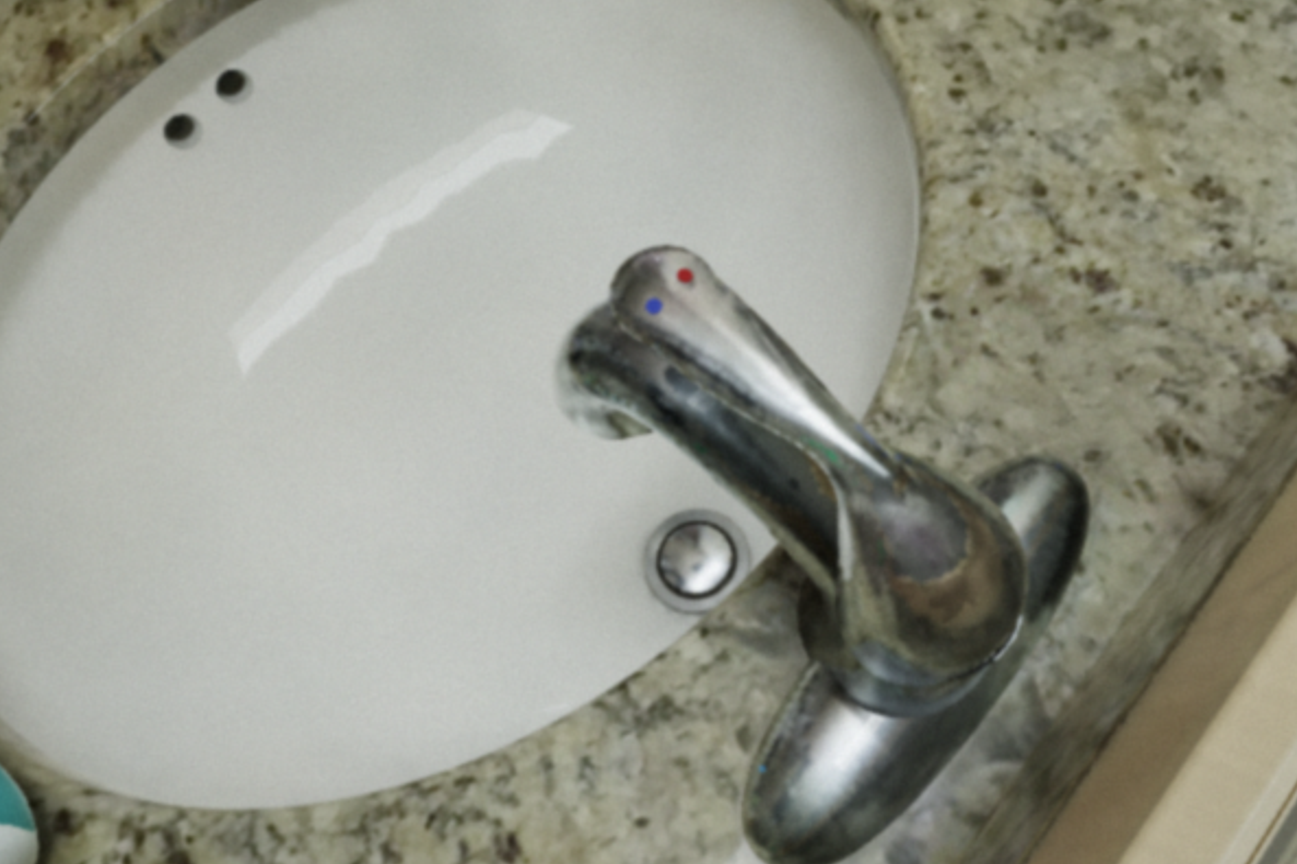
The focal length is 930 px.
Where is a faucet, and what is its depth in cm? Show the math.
Position in the image: (950, 574)
Endpoints: (695, 254), (984, 662)
Size in pixels = sqrt((984 - 695)^2 + (662 - 254)^2) = 500 px
Real size: about 11.4 cm
Distance = focal length * real size / size in pixels = 930 * 11.4 / 500 = 21.2 cm
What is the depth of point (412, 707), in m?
0.42
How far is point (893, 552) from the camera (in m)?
0.20
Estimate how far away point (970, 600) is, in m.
0.20
